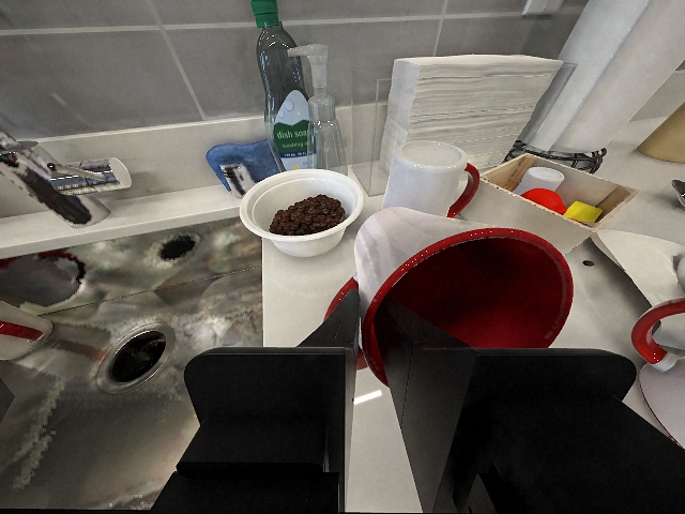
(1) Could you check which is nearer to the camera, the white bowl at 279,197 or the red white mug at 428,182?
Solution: red white mug
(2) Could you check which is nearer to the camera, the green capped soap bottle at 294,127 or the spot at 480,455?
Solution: spot at 480,455
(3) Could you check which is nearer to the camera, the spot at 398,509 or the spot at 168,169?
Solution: spot at 398,509
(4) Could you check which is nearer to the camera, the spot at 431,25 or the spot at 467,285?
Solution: spot at 467,285
